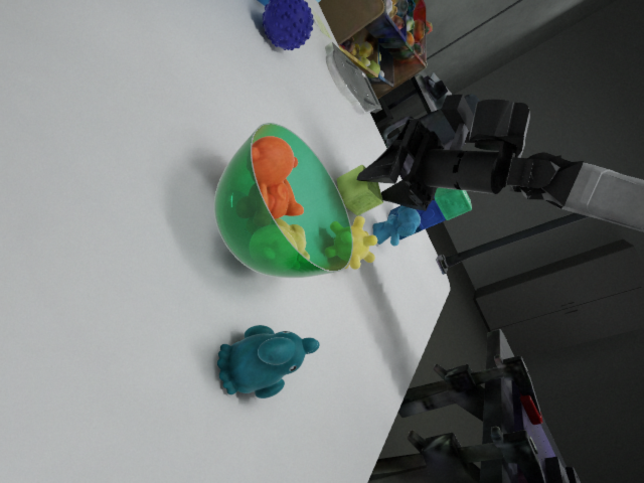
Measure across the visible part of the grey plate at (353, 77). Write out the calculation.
Actual size: about 18.9 cm
Edge pixels: (329, 43), (369, 112)
Size in pixels = sqrt((369 - 329)^2 + (112 - 43)^2) = 80 px
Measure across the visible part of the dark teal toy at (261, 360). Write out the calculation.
Actual size: about 6.6 cm
Edge pixels: (218, 355), (299, 366)
Size in pixels = sqrt((299 - 218)^2 + (366 - 355)^2) = 82 px
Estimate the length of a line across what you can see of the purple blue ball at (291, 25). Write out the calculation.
Actual size: about 8.3 cm
Edge pixels: (262, 25), (312, 25)
Size in pixels = 312 - 262 = 50 px
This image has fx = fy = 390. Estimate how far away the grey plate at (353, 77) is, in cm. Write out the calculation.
Distance = focal length * actual size / size in pixels = 390 * 18.9 / 80 = 92.1 cm
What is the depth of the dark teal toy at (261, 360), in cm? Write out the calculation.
Distance = focal length * actual size / size in pixels = 390 * 6.6 / 82 = 31.4 cm
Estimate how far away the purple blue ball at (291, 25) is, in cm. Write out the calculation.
Distance = focal length * actual size / size in pixels = 390 * 8.3 / 50 = 64.7 cm
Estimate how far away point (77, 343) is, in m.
0.231
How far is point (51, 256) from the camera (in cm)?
23.8
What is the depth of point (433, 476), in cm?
47.4
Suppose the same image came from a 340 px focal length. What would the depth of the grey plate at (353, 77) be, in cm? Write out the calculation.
Distance = focal length * actual size / size in pixels = 340 * 18.9 / 80 = 80.3 cm
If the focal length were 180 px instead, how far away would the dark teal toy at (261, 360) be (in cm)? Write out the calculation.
Distance = focal length * actual size / size in pixels = 180 * 6.6 / 82 = 14.5 cm
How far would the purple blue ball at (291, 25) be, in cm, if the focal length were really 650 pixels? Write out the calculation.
Distance = focal length * actual size / size in pixels = 650 * 8.3 / 50 = 107.9 cm
